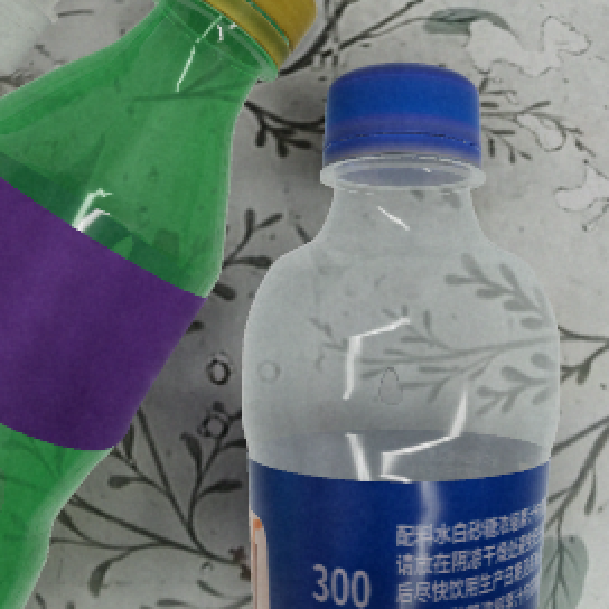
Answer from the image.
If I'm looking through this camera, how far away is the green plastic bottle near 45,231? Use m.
0.109 m
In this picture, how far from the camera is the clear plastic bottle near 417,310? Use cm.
10.5 cm
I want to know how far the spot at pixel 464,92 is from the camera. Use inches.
4.8 in
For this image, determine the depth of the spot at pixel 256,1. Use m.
0.124 m
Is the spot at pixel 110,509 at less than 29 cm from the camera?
yes
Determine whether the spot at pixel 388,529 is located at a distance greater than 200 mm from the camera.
no
